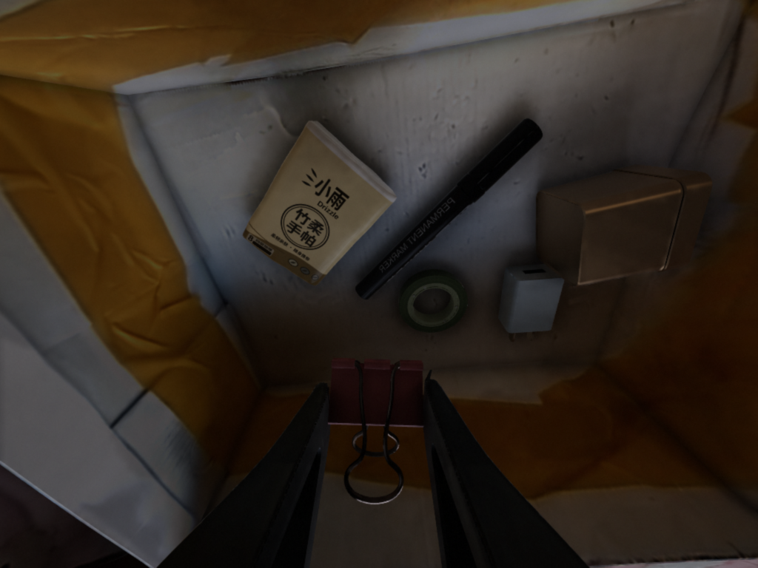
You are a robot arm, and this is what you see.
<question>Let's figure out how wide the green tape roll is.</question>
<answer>48 millimeters or so.</answer>
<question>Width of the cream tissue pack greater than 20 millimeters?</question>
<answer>yes</answer>
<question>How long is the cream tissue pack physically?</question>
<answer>It's 75 millimeters long.</answer>
